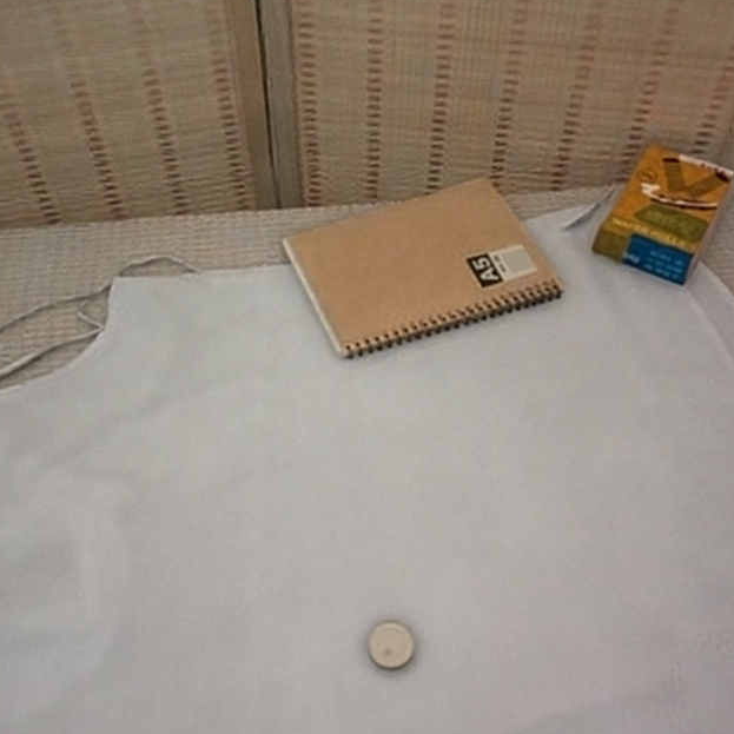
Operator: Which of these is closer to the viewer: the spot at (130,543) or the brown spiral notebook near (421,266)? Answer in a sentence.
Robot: Out of the spot at (130,543) and the brown spiral notebook near (421,266), closest to the camera is the spot at (130,543).
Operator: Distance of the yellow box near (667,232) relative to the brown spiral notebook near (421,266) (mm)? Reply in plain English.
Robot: Straight-line distance, the brown spiral notebook near (421,266) to the yellow box near (667,232): 222 mm.
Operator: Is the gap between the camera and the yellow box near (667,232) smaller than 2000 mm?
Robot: Yes.
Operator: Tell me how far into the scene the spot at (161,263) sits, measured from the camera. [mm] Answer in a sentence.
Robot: The distance between the lens and the spot at (161,263) is 759 mm.
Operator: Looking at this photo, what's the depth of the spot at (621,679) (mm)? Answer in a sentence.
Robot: Looking through the camera, the spot at (621,679) is about 533 mm away.
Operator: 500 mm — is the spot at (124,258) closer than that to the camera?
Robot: No.
